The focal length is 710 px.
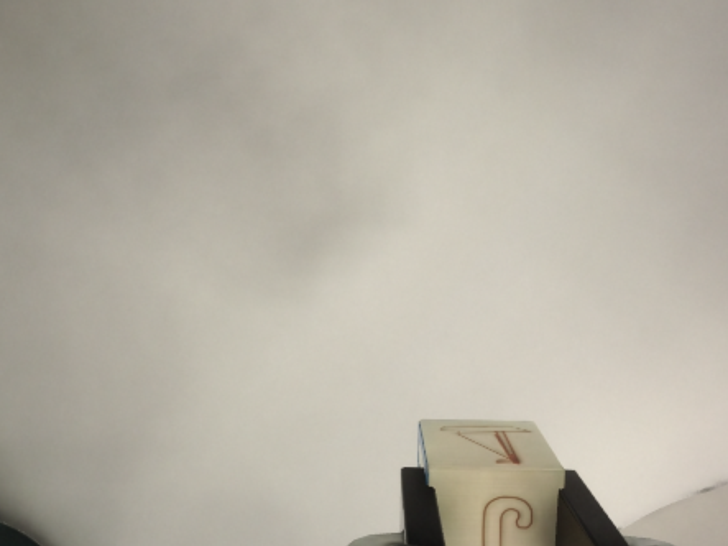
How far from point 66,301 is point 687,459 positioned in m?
0.250

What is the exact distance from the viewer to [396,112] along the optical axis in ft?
0.847

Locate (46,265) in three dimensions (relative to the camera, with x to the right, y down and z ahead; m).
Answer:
(-0.120, -0.003, 0.268)

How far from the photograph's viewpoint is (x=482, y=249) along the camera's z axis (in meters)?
0.267

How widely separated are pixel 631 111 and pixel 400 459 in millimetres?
158

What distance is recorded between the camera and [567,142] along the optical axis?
0.260 m

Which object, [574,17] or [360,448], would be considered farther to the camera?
[360,448]

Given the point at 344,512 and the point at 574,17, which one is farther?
the point at 344,512

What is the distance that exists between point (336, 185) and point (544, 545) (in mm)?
151

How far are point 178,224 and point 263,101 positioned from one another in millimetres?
56

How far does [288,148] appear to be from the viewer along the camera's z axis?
260 millimetres

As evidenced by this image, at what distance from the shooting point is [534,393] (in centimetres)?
27.6

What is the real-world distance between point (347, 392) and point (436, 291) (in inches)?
2.06

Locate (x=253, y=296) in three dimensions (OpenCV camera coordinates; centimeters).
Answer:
(-4.2, 0.9, 27.0)

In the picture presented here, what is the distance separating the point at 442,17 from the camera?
0.253m

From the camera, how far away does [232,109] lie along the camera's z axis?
0.258 m

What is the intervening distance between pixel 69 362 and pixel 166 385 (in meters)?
0.038

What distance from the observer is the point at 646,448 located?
28.0cm

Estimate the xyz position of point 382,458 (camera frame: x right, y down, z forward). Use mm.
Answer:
(7, 73, 281)

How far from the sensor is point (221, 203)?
264 millimetres
